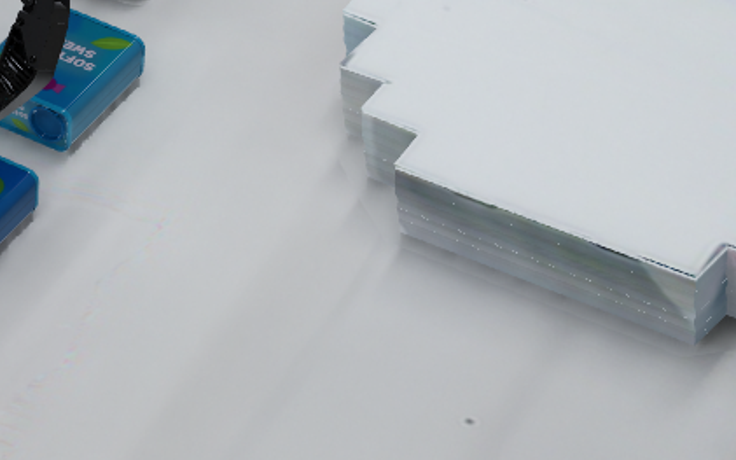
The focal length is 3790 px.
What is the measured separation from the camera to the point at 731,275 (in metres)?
2.439

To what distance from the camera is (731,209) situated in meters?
2.445

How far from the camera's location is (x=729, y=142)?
98.19 inches

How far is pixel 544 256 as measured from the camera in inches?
96.63

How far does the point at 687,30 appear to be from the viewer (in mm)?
2578

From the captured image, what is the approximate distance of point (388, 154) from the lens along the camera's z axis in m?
2.521

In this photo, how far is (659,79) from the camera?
2538 millimetres

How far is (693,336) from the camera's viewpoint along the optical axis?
2.440m

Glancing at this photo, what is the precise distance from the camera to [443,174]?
245.4 cm
